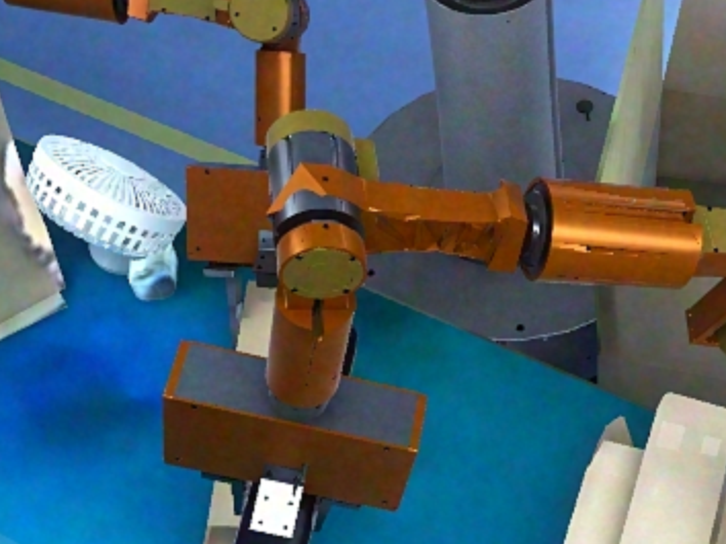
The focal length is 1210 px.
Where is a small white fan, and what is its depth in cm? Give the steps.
Location: (93, 208)
Edges: (35, 149), (178, 262)
Span in the image = √((178 - 35)² + (262 - 149)²) = 182 px
Physical span ≈ 16.7 cm
Distance = focal length · physical span / span in the image = 1210 · 16.7 / 182 = 111.0 cm
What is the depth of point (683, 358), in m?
1.18
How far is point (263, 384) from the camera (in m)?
0.74
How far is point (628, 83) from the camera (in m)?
1.12
